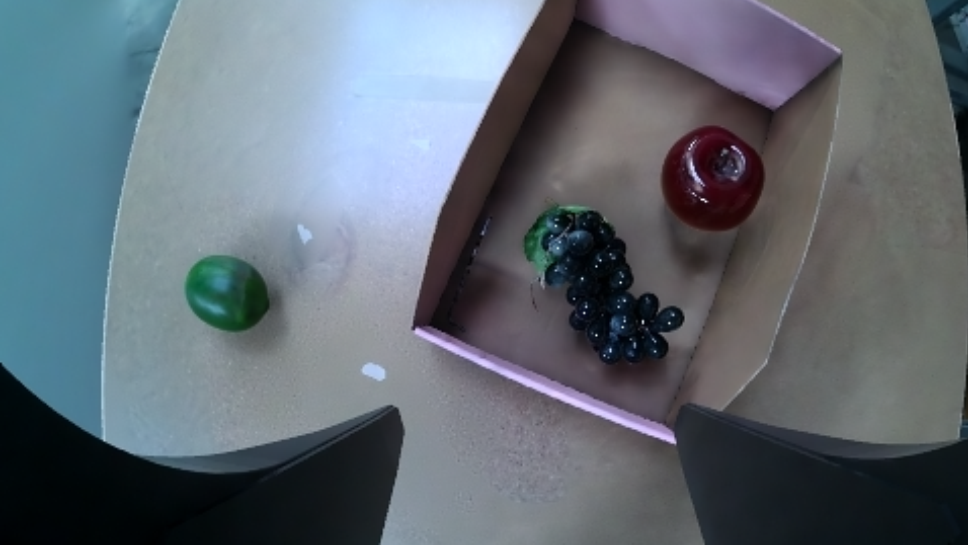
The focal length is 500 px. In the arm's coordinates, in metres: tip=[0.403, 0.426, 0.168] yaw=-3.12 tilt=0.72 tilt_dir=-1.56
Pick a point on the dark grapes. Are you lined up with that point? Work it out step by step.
Dark grapes: pixel (574, 242)
Going straight down, the gripper lands at: (521, 354)
Gap right in the image ≈ 0.033 m
Gap up in the image ≈ 0.077 m
Image right, in the arm's axes = (cos(yaw), sin(yaw)) = (cos(-3.12), sin(-3.12)) = (-1.000, -0.022)
Image up, in the arm's axes = (-sin(yaw), cos(yaw)) = (0.022, -1.000)
Move = gap right · image right + gap up · image up = 0.033 · (-1.000, -0.022) + 0.077 · (0.022, -1.000) = (-0.031, -0.078) m
New position = tip + move = (0.403, 0.426) + (-0.031, -0.078) = (0.372, 0.348) m
Length of the move = √((-0.031)² + (-0.078)²) = 0.084 m
Lined up (within 0.02 m)? 0.084 ≥ 0.02, so no
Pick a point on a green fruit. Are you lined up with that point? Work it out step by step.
Green fruit: pixel (207, 294)
Going straight down, the gripper lands at: (521, 354)
Gap right in the image ≈ -0.237 m
Gap up in the image ≈ 0.039 m
Image right, in the arm's axes = (cos(yaw), sin(yaw)) = (cos(-3.12), sin(-3.12)) = (-1.000, -0.022)
Image up, in the arm's axes = (-sin(yaw), cos(yaw)) = (0.022, -1.000)
Move = gap right · image right + gap up · image up = -0.237 · (-1.000, -0.022) + 0.039 · (0.022, -1.000) = (0.238, -0.034) m
New position = tip + move = (0.403, 0.426) + (0.238, -0.034) = (0.641, 0.392) m
Length of the move = √(0.238² + (-0.034)²) = 0.240 m
Lined up (within 0.02 m)? 0.240 ≥ 0.02, so no
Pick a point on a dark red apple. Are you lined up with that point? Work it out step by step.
Dark red apple: pixel (734, 177)
Going straight down, the gripper lands at: (521, 354)
Gap right in the image ≈ 0.142 m
Gap up in the image ≈ 0.120 m
Image right, in the arm's axes = (cos(yaw), sin(yaw)) = (cos(-3.12), sin(-3.12)) = (-1.000, -0.022)
Image up, in the arm's axes = (-sin(yaw), cos(yaw)) = (0.022, -1.000)
Move = gap right · image right + gap up · image up = 0.142 · (-1.000, -0.022) + 0.120 · (0.022, -1.000) = (-0.139, -0.123) m
New position = tip + move = (0.403, 0.426) + (-0.139, -0.123) = (0.264, 0.303) m
Length of the move = √((-0.139)² + (-0.123)²) = 0.186 m
Lined up (within 0.02 m)? 0.186 ≥ 0.02, so no
